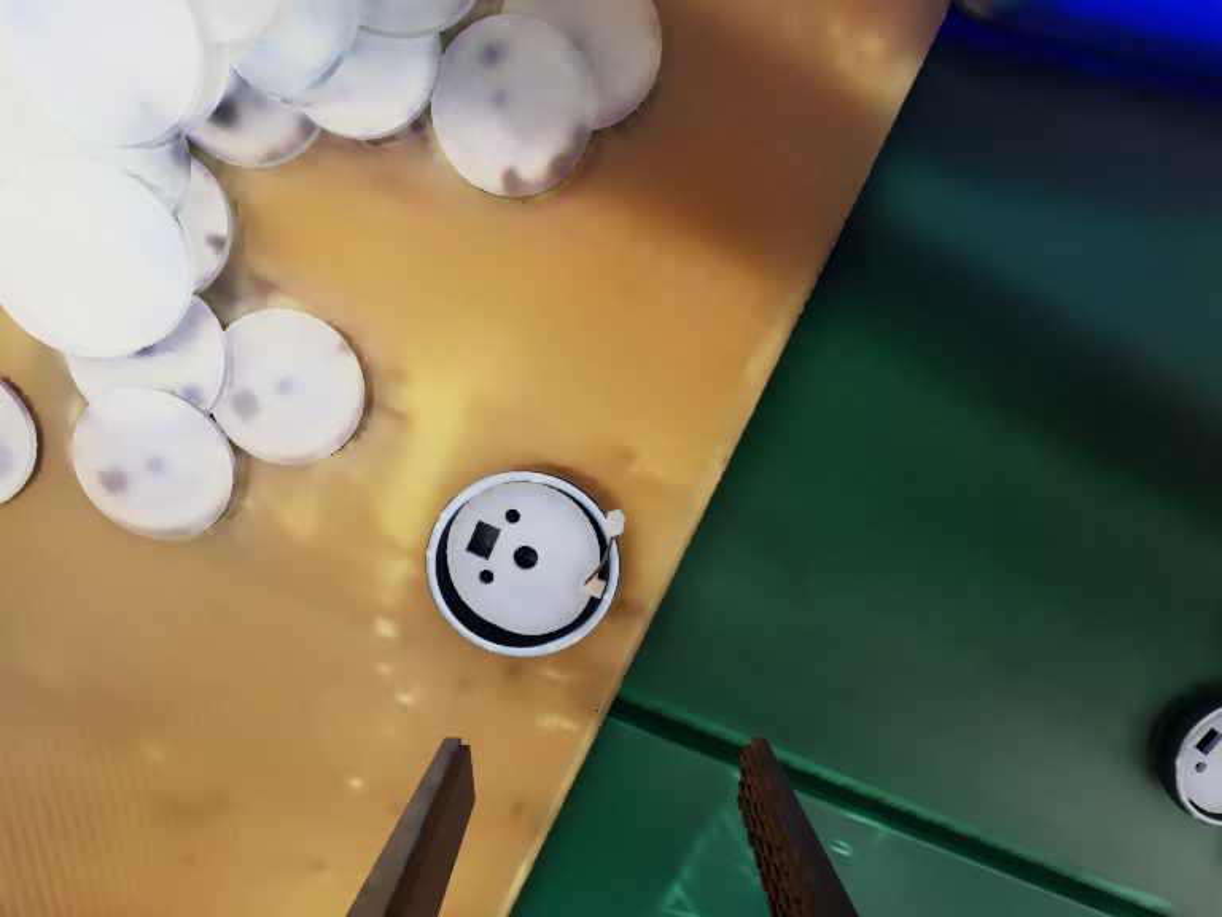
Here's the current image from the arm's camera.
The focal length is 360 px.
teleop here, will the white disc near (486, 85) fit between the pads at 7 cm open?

yes

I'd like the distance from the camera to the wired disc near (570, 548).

Roughly 12.7 cm from the viewpoint.

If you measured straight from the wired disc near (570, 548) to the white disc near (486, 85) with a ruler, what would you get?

Somewhere around 15.6 cm.

